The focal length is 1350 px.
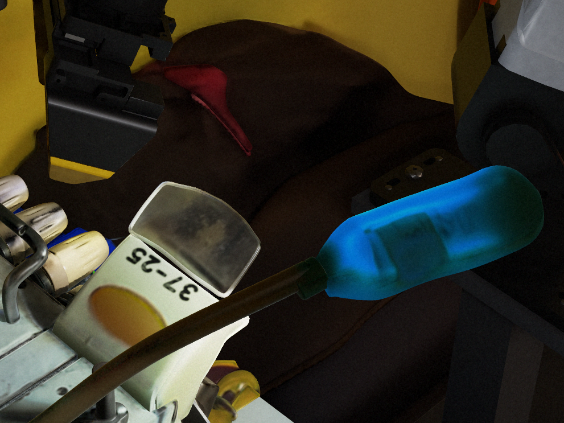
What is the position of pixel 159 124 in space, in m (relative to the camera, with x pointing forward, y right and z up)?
(1.117, -0.102, 0.072)

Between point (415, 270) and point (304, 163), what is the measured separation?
29.42 inches

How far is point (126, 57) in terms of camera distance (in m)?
0.698

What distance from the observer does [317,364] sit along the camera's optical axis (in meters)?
1.066

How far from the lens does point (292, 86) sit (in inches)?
45.75

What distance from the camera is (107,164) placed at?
710mm

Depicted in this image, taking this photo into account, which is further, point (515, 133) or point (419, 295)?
point (419, 295)

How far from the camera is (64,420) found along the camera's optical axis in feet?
1.302

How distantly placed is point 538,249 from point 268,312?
0.292m

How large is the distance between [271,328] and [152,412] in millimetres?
540

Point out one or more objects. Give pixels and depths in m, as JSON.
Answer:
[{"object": "blue gooseneck lamp", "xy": [373, 240], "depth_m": 0.409}]

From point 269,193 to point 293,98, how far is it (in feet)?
0.279

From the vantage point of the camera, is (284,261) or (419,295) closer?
(284,261)

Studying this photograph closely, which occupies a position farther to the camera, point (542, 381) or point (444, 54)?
point (542, 381)

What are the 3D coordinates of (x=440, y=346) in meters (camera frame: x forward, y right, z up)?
(1.212, 0.142, -0.121)

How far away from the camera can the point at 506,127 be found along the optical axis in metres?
0.728

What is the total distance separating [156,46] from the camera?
0.703 m

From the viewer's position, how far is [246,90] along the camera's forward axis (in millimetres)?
1157
